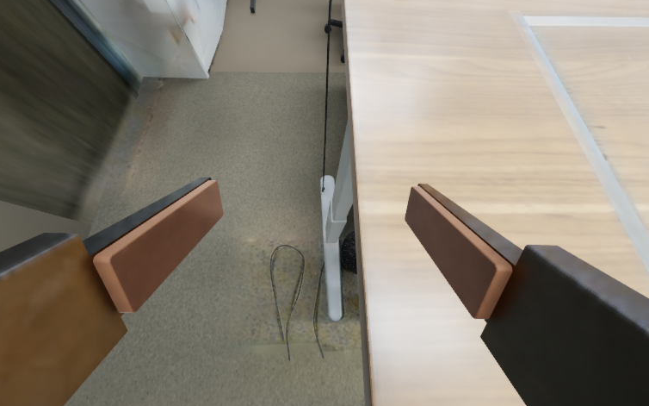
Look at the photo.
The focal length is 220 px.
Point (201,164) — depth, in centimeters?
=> It's roughly 115.9 cm from the lens.
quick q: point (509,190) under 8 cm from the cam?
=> no
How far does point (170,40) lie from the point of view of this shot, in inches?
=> 45.7 in or so.
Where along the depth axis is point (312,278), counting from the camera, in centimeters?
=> 97.1 cm.
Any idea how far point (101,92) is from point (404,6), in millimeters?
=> Estimated: 1496 mm.
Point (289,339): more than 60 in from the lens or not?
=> no
